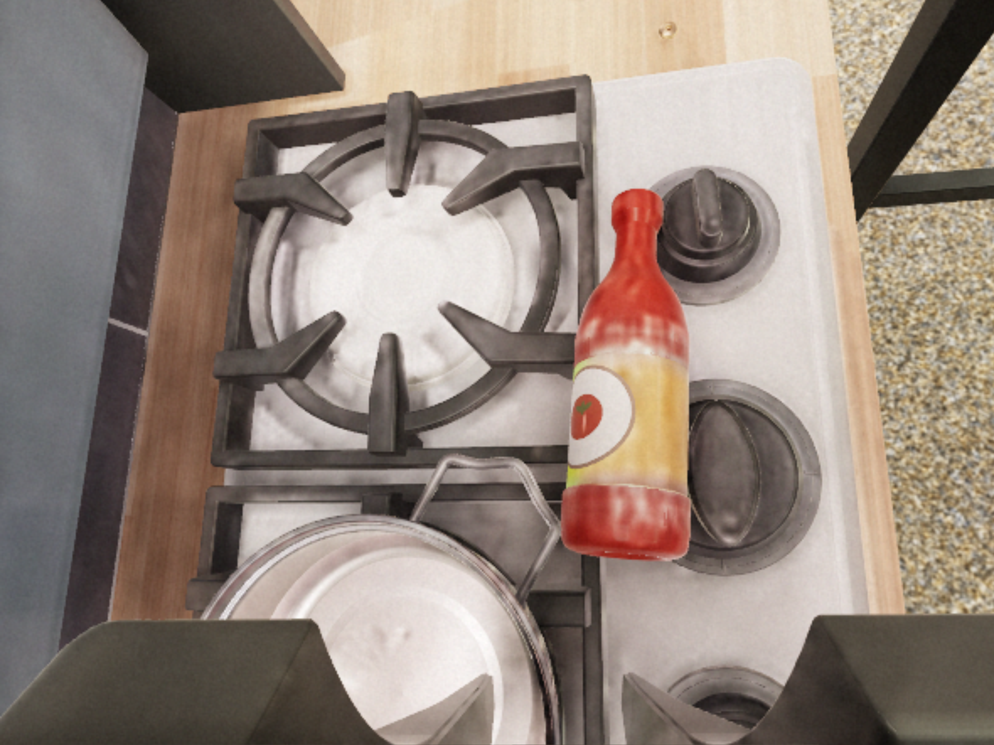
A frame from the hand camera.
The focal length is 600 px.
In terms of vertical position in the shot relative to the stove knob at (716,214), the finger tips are further down.
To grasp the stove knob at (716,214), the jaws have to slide right.
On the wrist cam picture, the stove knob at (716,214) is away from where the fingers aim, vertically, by 10.3cm up.
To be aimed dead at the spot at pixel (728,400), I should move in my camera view up.
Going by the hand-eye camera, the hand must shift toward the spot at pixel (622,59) up.
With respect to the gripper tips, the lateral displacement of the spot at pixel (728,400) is 5.1cm right.
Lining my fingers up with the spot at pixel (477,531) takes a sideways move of 2.5cm left.
